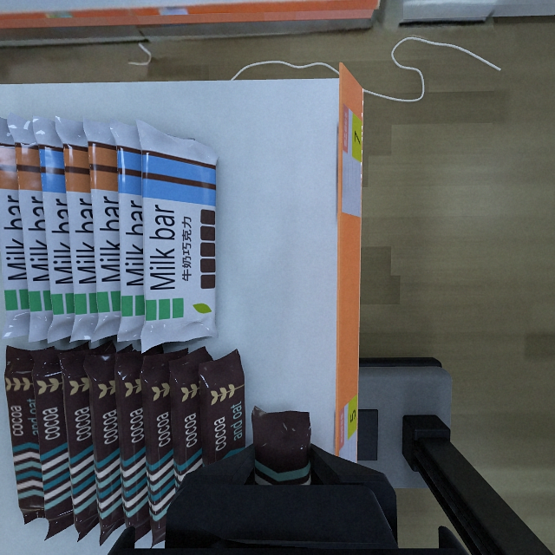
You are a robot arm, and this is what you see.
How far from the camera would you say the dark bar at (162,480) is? That's 192 mm.
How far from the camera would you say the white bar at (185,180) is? That's 183 mm.
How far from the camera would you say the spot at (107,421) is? That's 189 mm.
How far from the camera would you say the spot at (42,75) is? That's 1080 mm.
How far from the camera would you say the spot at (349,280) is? That's 203 mm.
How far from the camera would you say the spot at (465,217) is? That's 1097 mm.
